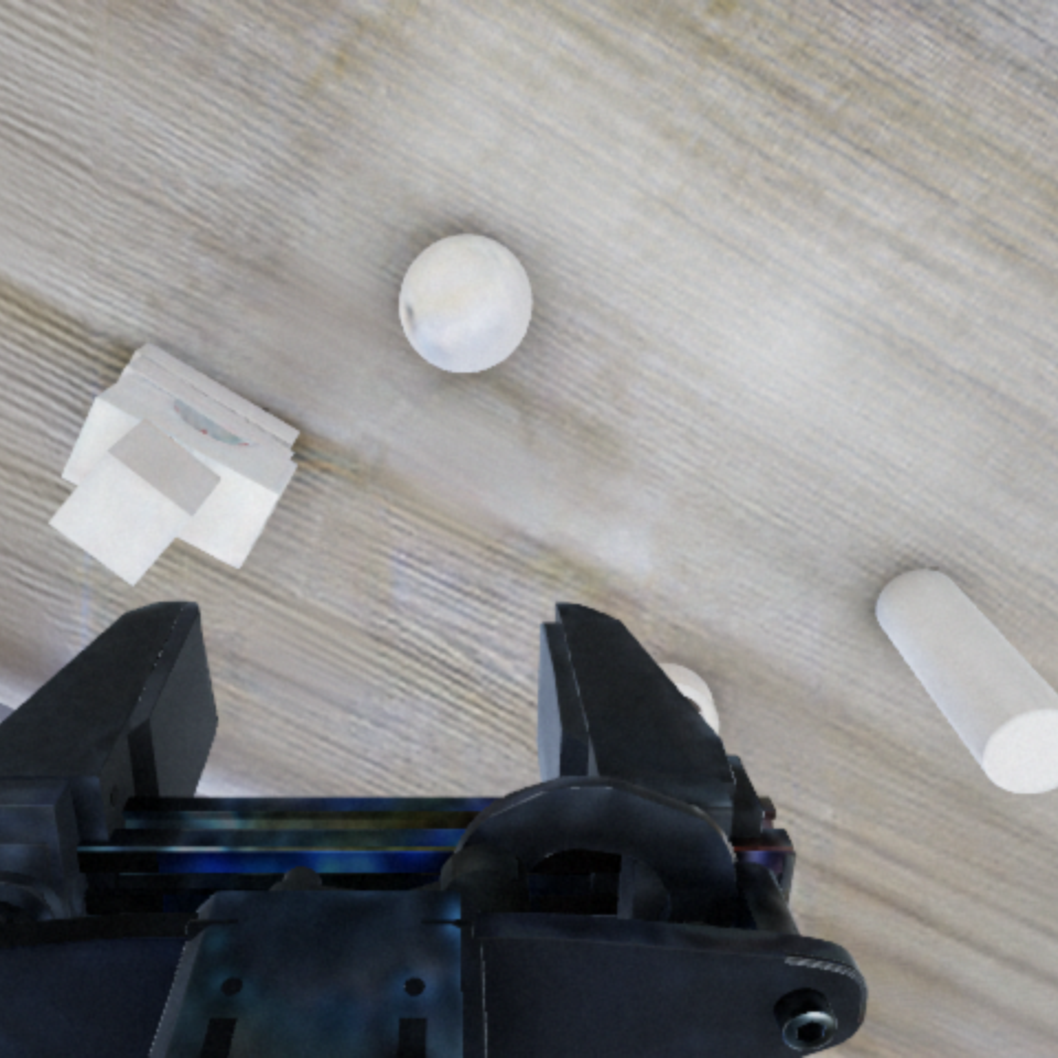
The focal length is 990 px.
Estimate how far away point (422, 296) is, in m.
0.299
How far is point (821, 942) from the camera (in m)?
0.098
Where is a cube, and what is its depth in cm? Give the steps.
Location: (117, 501)
Edges: (92, 555), (180, 445)
Size in the image = √((180 − 92)² + (555 − 445)²) = 141 px
Physical size ≈ 4.1 cm
Depth = focal length × physical size / size in the image = 990 × 4.1 / 141 = 28.8 cm
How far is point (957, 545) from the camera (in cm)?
36.1
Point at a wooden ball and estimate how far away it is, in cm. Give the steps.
Location: (470, 329)
Edges: (465, 233), (465, 372)
Size in the image = 372 − 233 = 139 px
Physical size ≈ 4.2 cm
Depth = focal length × physical size / size in the image = 990 × 4.2 / 139 = 29.9 cm
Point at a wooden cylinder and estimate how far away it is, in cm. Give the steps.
Location: (1003, 741)
Edges: (944, 713), (1015, 648)
Size in the image = √((1015 − 944)² + (713 − 648)²) = 96 px
Physical size ≈ 3.0 cm
Depth = focal length × physical size / size in the image = 990 × 3.0 / 96 = 30.9 cm
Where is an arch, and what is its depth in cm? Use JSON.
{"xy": [241, 468], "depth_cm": 30.4}
